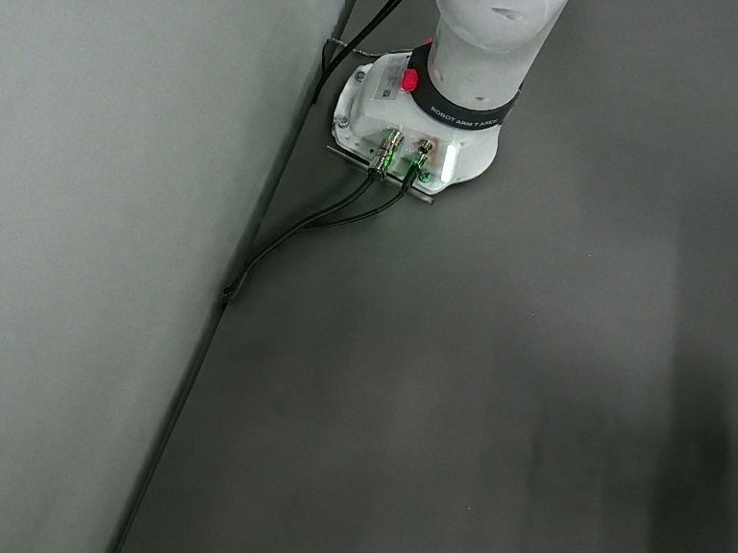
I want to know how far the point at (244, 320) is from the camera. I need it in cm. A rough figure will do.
72 centimeters
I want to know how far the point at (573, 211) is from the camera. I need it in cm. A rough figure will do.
82 centimeters
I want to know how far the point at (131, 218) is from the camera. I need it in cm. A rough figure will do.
42 centimeters
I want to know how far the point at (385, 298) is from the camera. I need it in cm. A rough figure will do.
75 centimeters
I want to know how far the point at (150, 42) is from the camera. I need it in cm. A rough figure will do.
36 centimeters
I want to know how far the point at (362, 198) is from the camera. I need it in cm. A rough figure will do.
79 centimeters
